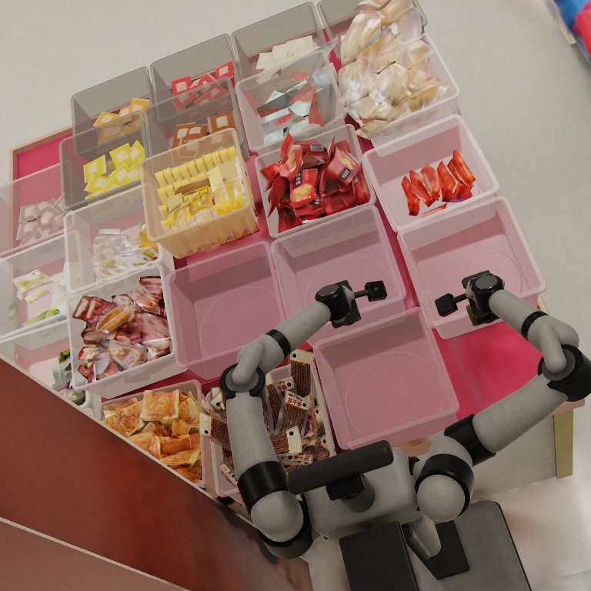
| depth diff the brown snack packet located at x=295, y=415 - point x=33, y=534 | 0.8 metres |
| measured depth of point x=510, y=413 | 1.4 metres |
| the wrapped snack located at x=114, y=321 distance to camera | 2.1 metres |
